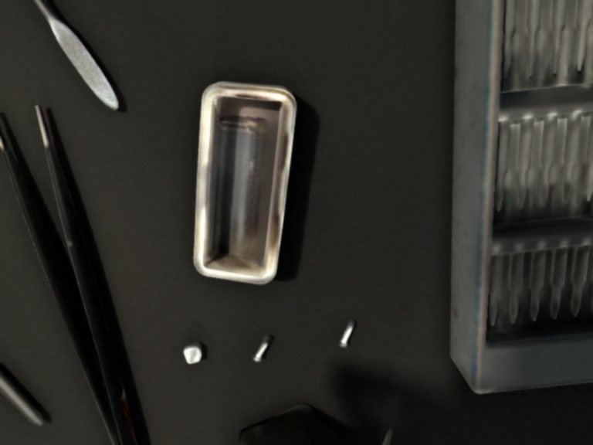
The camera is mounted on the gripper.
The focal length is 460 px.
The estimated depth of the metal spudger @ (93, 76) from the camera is 14.1cm.
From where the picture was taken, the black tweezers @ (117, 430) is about 17.2cm away.
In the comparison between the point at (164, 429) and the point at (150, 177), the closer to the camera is the point at (150, 177).
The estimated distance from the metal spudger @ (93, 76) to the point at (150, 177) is 3.5cm.
